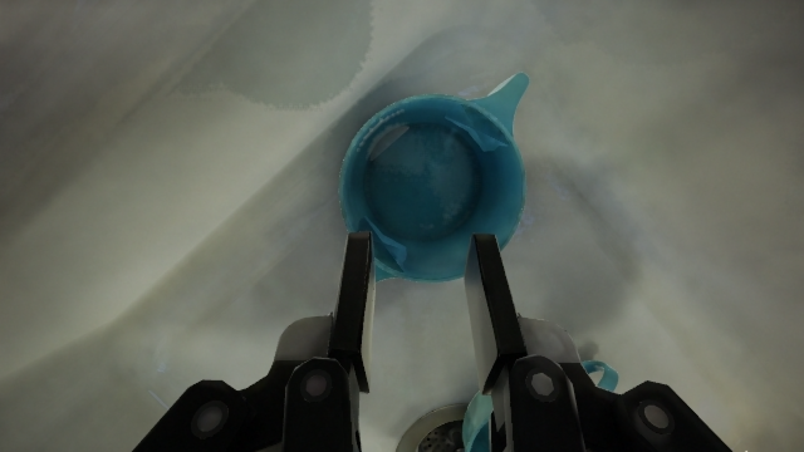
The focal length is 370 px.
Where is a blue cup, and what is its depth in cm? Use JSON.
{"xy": [451, 178], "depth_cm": 25.4}
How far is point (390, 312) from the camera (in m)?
0.27
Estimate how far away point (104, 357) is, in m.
0.24
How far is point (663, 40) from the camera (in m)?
0.14
